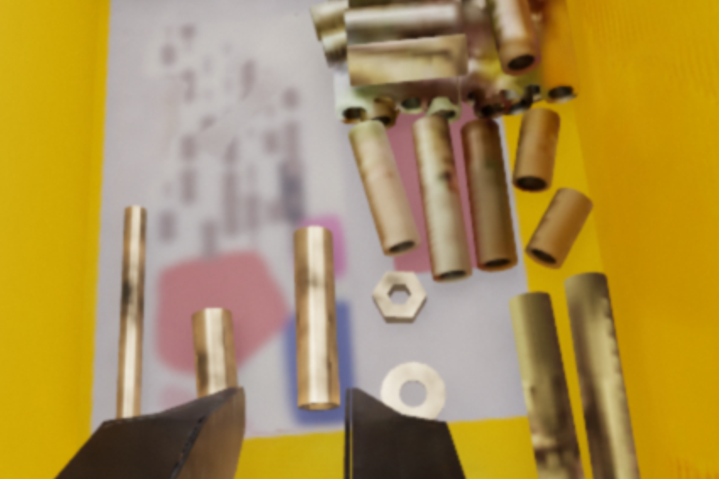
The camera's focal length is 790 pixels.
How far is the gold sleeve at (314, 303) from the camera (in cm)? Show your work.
Actual size ~ 3.8 cm
Edge pixels: (311, 226), (319, 411)
Apparent size = sqrt((319 - 311)**2 + (411 - 226)**2) = 185 px
Depth = focal length * actual size / apparent size = 790 * 3.8 / 185 = 16.2 cm
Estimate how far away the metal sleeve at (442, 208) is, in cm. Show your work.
Actual size ~ 3.7 cm
Edge pixels: (429, 115), (453, 282)
Apparent size = sqrt((453 - 429)**2 + (282 - 115)**2) = 169 px
Depth = focal length * actual size / apparent size = 790 * 3.7 / 169 = 17.3 cm
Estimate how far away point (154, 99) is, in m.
0.189
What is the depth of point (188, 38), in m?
0.194
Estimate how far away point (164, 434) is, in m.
0.089
